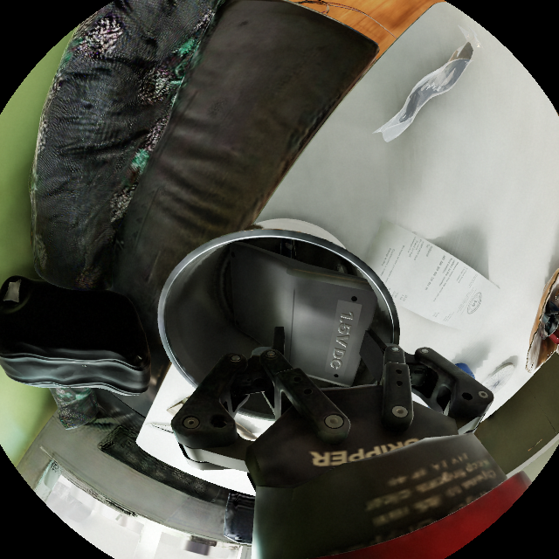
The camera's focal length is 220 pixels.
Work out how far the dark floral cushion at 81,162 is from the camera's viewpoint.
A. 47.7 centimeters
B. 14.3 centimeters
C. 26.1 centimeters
C

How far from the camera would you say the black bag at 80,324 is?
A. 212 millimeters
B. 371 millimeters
B

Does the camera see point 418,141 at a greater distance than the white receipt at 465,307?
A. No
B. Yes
A

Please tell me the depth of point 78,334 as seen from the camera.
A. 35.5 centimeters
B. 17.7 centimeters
A

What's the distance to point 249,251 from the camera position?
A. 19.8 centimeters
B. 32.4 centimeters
A

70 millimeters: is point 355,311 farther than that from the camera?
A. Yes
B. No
A

